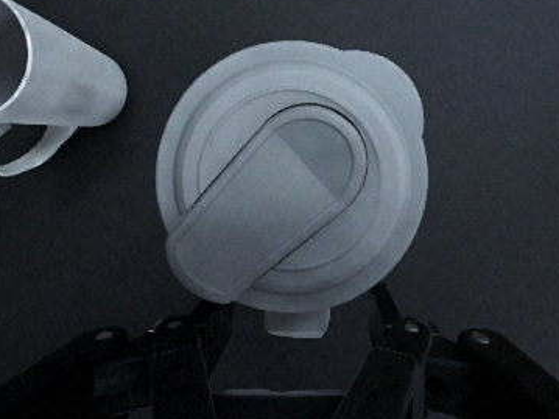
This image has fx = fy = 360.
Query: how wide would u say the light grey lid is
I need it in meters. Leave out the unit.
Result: 0.086
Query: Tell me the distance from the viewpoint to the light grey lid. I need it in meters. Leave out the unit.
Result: 0.106
